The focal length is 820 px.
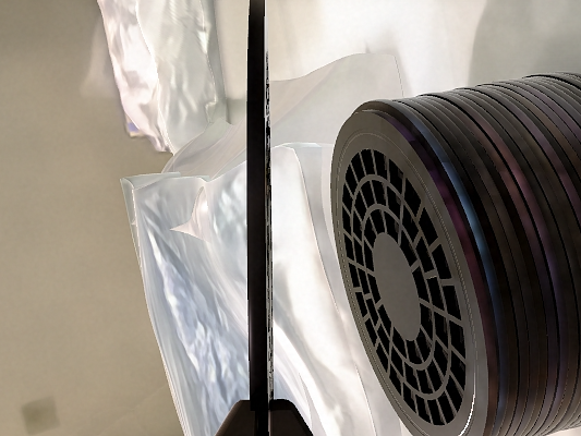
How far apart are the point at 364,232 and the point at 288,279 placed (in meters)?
0.138

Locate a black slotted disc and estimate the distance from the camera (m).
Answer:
(259, 280), 0.104 m

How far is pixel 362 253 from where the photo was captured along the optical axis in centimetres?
26.0

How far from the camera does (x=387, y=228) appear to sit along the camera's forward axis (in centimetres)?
22.7

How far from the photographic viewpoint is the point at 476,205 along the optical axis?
0.613ft

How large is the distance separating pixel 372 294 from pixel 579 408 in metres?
0.071

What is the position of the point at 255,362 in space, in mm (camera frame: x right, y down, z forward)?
(-4, 19, 105)

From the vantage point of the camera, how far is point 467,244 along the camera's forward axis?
184mm

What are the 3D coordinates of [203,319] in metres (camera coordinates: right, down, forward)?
(-0.055, 0.065, 0.521)

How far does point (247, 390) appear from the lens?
0.493 metres

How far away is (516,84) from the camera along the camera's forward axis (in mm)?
221

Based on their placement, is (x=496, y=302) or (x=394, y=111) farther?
(x=394, y=111)

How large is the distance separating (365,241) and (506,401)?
7.1 centimetres

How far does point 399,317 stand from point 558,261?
0.059m

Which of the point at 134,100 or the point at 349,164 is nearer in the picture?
the point at 349,164

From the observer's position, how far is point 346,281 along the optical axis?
0.907 feet

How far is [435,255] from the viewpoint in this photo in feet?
0.660

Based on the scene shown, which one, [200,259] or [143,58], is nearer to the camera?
[200,259]
